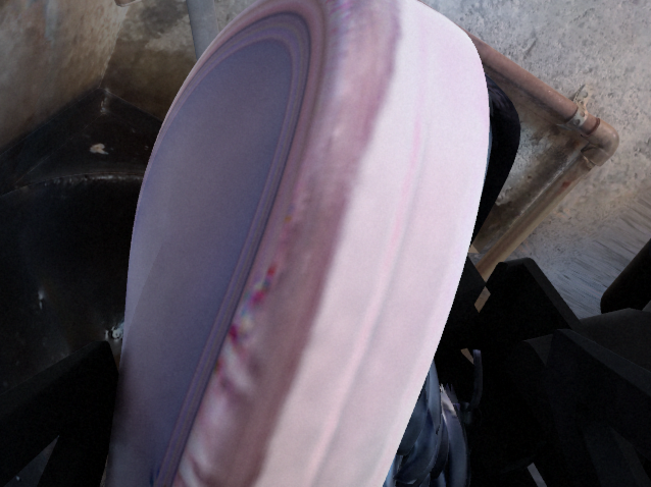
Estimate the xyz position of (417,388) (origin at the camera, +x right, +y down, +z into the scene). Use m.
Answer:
(0.012, 0.018, 0.069)

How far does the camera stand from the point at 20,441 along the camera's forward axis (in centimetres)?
8.2

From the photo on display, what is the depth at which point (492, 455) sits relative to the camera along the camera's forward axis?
22.5cm

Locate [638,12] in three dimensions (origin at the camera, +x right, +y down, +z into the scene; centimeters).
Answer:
(34.4, -25.4, 60.2)

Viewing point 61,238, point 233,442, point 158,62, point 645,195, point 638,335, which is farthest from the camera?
point 645,195

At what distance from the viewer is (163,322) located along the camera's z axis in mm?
80

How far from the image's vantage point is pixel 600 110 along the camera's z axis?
0.663 m

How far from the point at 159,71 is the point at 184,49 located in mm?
43

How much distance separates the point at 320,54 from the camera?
69 mm

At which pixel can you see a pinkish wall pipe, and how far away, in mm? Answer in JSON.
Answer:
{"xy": [494, 68], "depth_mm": 619}

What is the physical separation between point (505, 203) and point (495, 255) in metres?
0.074

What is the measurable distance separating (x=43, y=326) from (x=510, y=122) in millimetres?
600

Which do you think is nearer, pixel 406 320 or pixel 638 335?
pixel 406 320

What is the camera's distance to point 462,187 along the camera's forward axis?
0.221ft

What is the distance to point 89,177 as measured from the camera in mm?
585

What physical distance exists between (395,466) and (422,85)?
0.368 feet

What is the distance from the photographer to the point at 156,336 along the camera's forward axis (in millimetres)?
82

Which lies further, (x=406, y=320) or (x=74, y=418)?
(x=74, y=418)
